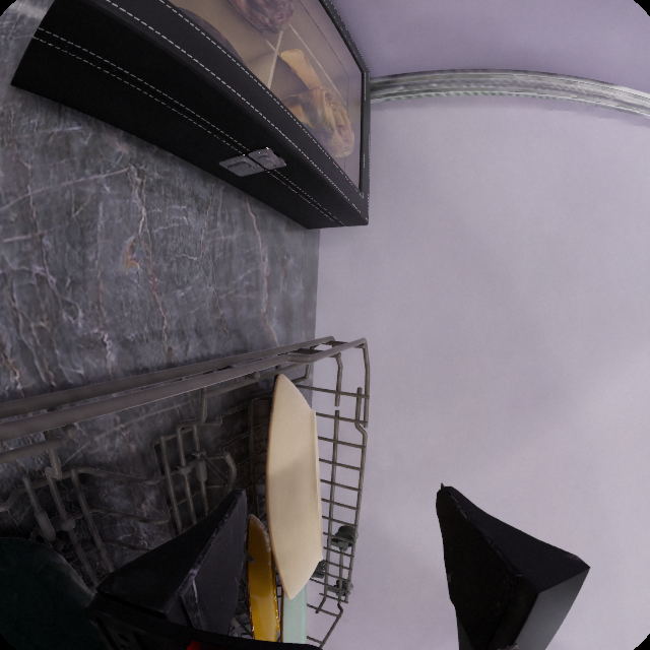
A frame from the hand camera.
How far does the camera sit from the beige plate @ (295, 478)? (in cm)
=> 17.5 cm
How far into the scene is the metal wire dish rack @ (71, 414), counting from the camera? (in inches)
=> 2.7 in
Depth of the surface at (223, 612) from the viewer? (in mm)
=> 71 mm
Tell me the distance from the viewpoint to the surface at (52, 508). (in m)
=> 0.105 m
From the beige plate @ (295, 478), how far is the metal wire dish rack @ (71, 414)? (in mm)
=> 139 mm
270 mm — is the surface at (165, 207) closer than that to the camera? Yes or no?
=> Yes
